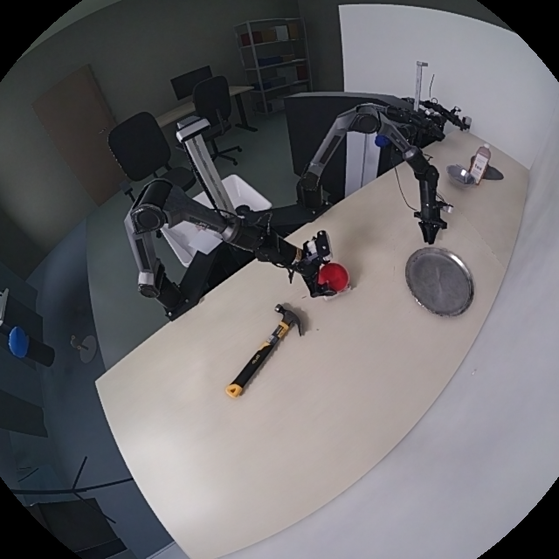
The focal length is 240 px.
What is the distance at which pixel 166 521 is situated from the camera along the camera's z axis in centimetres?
35.5

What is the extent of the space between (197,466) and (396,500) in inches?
19.22

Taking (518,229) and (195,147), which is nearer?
(195,147)

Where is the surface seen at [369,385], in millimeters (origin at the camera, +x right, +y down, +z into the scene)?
(225, 267, 522)

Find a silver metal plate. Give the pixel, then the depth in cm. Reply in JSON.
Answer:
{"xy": [441, 271], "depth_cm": 65.1}

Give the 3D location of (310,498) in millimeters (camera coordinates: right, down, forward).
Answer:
(74, 523, 388)

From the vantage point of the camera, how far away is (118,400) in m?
0.572

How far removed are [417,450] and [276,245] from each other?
52.4 centimetres

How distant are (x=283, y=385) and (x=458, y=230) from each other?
85.1 cm

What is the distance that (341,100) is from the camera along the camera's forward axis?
3.936 feet

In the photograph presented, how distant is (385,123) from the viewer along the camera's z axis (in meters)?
0.475

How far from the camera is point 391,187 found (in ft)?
2.935

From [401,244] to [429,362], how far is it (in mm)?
401

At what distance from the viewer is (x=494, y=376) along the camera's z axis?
0.275 metres

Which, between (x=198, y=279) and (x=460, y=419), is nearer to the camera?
(x=460, y=419)

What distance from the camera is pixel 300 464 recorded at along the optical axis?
44.2 centimetres

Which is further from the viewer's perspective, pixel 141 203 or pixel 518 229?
pixel 518 229

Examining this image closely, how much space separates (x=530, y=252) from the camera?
1.381ft

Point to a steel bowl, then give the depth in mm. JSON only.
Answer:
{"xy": [465, 181], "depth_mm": 867}
